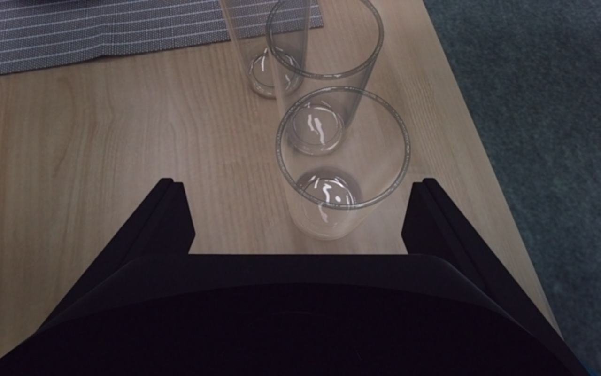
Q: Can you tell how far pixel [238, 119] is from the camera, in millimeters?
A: Roughly 277 millimeters.
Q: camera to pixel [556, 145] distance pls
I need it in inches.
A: Roughly 36.6 inches.
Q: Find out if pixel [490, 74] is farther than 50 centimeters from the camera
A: Yes.
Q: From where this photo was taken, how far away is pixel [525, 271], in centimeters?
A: Roughly 23.7 centimeters.
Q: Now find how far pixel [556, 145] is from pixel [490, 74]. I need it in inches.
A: Roughly 11.4 inches.
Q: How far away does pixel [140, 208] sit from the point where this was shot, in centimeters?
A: Roughly 8.5 centimeters.
